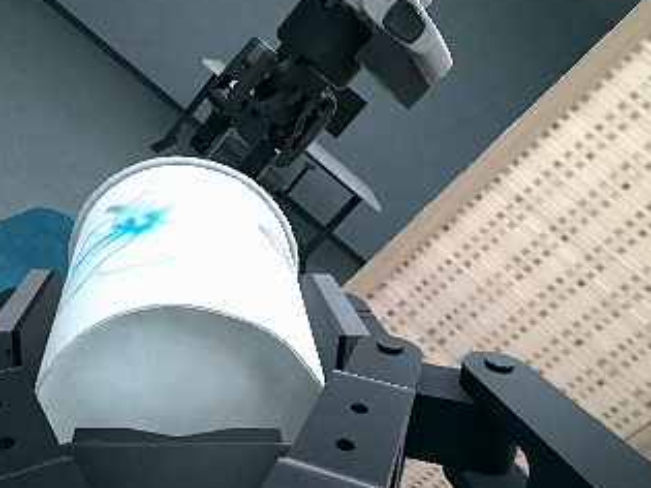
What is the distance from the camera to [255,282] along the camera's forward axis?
0.11 meters

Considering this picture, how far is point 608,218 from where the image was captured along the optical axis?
35.73 inches

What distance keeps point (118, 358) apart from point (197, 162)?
0.08 m

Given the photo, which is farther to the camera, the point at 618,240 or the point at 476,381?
the point at 618,240

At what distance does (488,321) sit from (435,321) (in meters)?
0.08

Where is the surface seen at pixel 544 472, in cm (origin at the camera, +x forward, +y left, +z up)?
(9.3, -3.1, -3.3)

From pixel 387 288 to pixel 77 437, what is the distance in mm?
893

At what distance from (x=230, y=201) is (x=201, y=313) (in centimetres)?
5.4

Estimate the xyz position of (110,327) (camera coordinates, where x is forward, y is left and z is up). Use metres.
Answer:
(0.092, 0.036, -0.014)

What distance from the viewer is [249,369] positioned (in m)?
0.10

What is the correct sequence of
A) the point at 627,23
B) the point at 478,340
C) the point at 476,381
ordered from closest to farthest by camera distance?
the point at 476,381 → the point at 627,23 → the point at 478,340

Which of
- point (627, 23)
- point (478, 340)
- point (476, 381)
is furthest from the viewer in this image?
point (478, 340)

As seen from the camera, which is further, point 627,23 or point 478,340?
point 478,340

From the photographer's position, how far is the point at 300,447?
0.07 meters

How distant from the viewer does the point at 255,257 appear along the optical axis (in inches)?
4.67

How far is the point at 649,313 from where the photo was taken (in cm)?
91.9

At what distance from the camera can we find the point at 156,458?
7.7cm

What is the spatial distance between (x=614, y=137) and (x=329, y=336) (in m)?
0.87

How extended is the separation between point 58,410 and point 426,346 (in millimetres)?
903

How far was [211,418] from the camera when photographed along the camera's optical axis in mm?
102

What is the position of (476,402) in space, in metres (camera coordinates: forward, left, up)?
(0.109, -0.025, -0.028)

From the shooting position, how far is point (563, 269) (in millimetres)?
925
